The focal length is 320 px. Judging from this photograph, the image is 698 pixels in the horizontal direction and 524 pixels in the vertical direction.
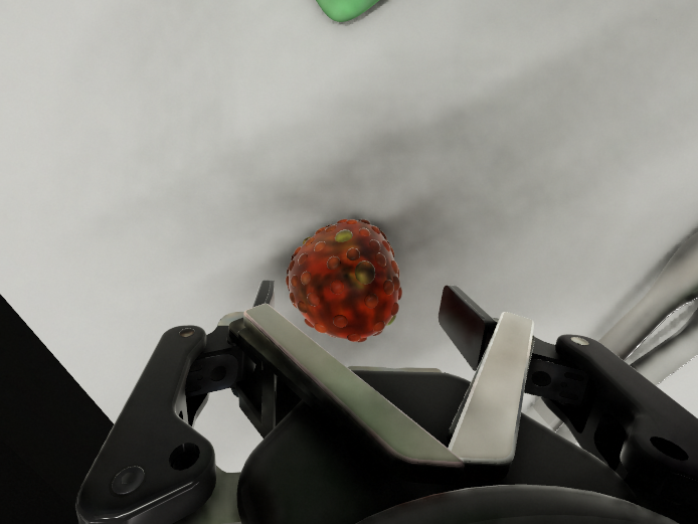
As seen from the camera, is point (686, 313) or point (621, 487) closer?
point (621, 487)

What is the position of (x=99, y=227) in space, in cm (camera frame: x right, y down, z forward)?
(-16.2, -2.4, 18.1)

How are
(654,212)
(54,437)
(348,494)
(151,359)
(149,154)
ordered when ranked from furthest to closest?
(54,437) → (654,212) → (149,154) → (151,359) → (348,494)

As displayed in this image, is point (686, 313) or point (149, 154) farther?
point (686, 313)

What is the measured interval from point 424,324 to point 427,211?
8.3cm

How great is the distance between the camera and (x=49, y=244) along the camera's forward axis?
7.04 inches

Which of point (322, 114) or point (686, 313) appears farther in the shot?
point (686, 313)

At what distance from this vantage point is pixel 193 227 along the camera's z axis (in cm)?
19.1

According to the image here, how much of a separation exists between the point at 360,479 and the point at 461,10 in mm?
220

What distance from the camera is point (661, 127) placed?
21.8 cm

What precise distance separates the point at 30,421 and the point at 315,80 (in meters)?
1.573

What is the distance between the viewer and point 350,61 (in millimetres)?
173

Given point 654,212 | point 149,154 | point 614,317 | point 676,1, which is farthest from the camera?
point 614,317

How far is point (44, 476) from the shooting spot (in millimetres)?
1131

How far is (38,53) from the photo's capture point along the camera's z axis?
14.3cm

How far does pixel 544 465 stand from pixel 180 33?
22.9cm

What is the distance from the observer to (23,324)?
0.913 m

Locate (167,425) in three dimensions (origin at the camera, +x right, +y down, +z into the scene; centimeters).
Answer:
(-4.2, 3.6, 7.0)

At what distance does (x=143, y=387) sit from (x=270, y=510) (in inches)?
1.73

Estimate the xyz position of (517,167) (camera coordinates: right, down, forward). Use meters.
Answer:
(0.102, -0.063, 0.212)

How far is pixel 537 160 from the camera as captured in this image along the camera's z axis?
0.212 metres

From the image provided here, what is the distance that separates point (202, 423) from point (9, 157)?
0.732ft

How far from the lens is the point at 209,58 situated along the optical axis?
0.159m
